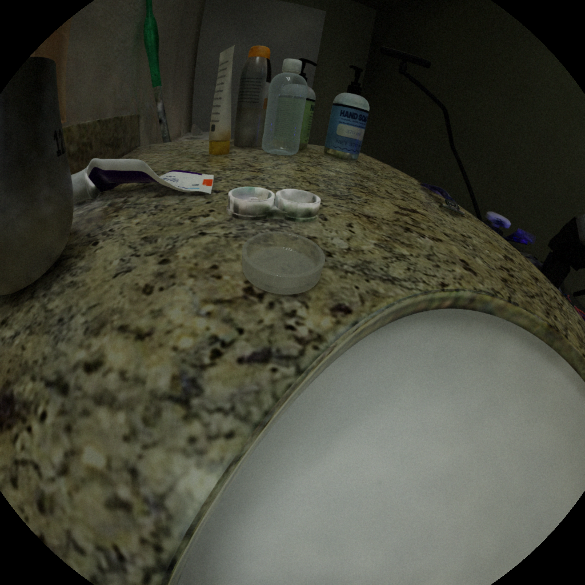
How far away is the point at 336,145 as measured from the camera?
0.369 m

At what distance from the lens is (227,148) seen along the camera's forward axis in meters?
0.301

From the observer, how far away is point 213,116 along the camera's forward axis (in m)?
0.263

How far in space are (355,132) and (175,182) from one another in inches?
12.85

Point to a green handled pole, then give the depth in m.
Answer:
[158, 95], 0.334 m

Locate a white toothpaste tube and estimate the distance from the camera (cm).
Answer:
(108, 170), 14.1 cm

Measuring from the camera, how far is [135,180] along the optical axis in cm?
16.5

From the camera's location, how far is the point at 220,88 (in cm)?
23.4

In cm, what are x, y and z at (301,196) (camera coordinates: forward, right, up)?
(16.8, 0.7, 7.0)

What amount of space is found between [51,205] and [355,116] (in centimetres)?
42.6

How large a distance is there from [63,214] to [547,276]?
0.642 m

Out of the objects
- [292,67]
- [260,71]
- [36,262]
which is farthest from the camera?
[260,71]

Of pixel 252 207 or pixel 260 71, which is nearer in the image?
pixel 252 207

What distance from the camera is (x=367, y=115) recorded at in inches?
13.21

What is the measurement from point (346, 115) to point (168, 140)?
37.6 cm

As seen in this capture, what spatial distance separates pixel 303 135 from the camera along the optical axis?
14.60 inches

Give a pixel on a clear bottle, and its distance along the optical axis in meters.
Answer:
(288, 105), 0.278 meters

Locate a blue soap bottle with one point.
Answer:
[351,127]

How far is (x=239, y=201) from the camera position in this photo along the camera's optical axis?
13.9 cm

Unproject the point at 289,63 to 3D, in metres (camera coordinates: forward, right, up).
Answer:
(0.242, -0.005, 0.331)

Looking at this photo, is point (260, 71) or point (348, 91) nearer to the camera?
point (260, 71)
